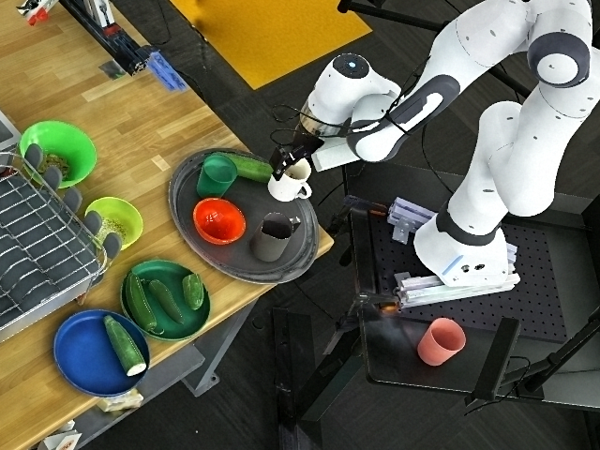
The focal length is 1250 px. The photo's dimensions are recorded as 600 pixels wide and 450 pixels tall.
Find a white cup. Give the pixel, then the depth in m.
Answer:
[295, 186], 2.629 m

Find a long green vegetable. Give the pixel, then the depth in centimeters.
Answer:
(135, 305), 242.1 centimeters

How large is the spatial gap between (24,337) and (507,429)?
1.71 meters

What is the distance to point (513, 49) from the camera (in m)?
2.25

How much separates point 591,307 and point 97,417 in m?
1.19

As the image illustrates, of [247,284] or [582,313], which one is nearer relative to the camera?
[247,284]

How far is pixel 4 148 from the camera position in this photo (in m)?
2.42

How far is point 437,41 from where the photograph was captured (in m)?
2.30

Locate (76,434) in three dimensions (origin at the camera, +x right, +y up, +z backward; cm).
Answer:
(-50.0, -46.9, -278.5)

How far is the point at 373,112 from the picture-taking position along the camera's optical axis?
2.38 meters

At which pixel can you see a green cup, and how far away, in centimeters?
(213, 175), 269.5 centimeters

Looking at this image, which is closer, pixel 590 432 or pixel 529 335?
pixel 529 335

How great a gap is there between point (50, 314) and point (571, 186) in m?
2.38

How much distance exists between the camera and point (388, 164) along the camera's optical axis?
2933 mm

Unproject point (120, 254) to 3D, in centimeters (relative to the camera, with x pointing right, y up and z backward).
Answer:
(-36.3, -6.0, -251.8)

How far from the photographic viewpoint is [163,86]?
2828 millimetres

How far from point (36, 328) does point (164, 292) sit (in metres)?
0.26

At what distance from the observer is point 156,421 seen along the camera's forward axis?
3.19 meters

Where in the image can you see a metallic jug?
[265,241]

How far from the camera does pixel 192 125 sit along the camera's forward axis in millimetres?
2791

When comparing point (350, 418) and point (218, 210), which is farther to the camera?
point (350, 418)

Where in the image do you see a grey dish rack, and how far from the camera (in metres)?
(109, 250), 2.396 metres
